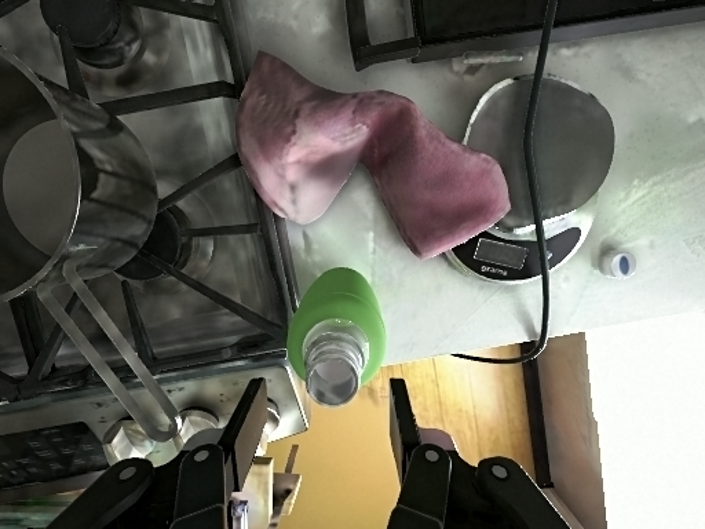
Question: Find the gripper displacement, left-right and up-down in the camera view, that aligns it with the pink cloth at x=285, y=156. Use inches. Use a full sentence.
Answer: To point right at the pink cloth at x=285, y=156, I need to shift 1.8 inches left and 4.5 inches up.

Question: Compared with the jaws, is the steel pot at x=73, y=212 on the left or the right? Use a full sentence.
Answer: To reach the steel pot at x=73, y=212, the hand has to go left.

Question: What is the full left/right, up/down, forward/back move of the jaws toward the green bottle at x=322, y=339 in inches? Use a full sentence.
Answer: For the tool tip to get to the green bottle at x=322, y=339, move it 0.2 inches left, 0.4 inches up and 1.2 inches forward.

Question: lateral offset of the white bottle cap at x=610, y=259 from the gripper fingers in inches? Use a full sentence.
Answer: Relative to the jaws, the side-to-side position of the white bottle cap at x=610, y=259 is 11.4 inches right.

Question: Based on the wrist camera, what up or down move of the end effector aligns it with the white bottle cap at x=610, y=259 in inches? Use a full sentence.
Answer: For the arm to point straight at the white bottle cap at x=610, y=259, its up/down shift in the gripper's own frame is 0.4 inches up.

Question: In this wrist-cam shot, is point x=109, y=11 right of the fingers?
Answer: nope

Question: Tell me which way, left or right, the TCP should go for point x=37, y=323. Tell me briefly.
Answer: To center on point x=37, y=323, the arm must translate left.

